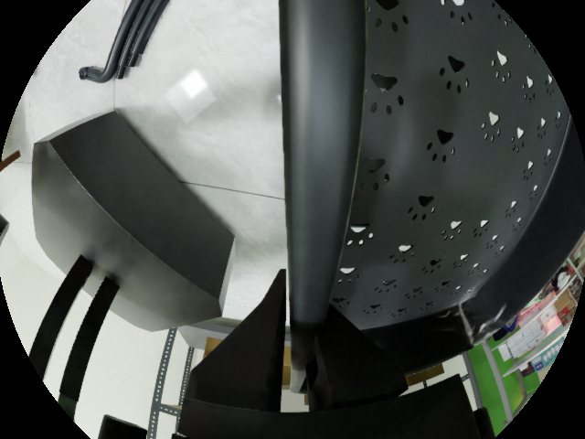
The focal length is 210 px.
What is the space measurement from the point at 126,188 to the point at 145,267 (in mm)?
163

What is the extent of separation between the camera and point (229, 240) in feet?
1.756

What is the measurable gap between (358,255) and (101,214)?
40.9 centimetres

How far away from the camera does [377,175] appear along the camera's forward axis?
0.375ft

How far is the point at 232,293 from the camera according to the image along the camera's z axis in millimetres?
800

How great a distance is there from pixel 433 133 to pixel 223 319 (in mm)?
1155

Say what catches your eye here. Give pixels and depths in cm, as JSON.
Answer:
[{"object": "display shelving", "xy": [485, 345], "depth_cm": 82.3}, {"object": "black handle bar", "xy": [107, 78], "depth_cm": 26.1}]

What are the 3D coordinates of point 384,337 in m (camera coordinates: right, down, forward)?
(0.130, 0.166, 0.237)

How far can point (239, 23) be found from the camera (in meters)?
0.265

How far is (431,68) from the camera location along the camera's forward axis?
72 millimetres

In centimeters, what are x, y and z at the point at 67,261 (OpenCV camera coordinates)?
(-71.2, 13.1, 35.4)

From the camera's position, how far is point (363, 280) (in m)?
0.177

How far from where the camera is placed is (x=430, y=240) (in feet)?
0.491

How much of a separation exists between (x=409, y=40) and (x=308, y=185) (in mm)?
112

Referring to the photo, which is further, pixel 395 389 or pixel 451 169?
pixel 451 169

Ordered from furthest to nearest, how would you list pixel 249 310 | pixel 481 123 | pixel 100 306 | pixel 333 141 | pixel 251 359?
pixel 249 310, pixel 100 306, pixel 481 123, pixel 251 359, pixel 333 141

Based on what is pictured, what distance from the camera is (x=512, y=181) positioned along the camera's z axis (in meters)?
0.110

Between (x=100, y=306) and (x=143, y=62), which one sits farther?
(x=100, y=306)
